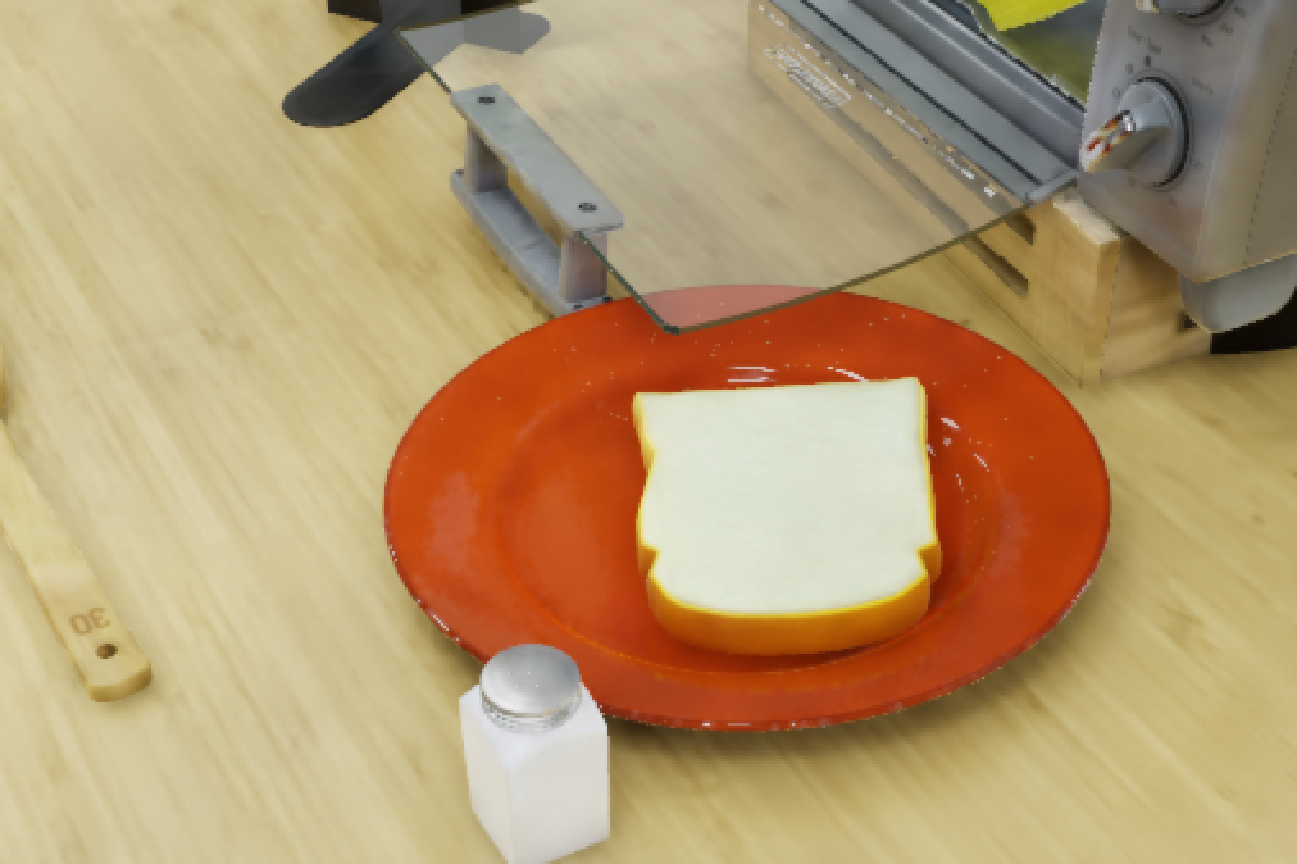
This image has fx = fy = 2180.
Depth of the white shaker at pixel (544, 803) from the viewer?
0.666m.
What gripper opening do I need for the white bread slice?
0.104m.
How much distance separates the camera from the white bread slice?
0.766m.
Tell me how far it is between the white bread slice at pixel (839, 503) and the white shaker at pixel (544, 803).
0.180m.
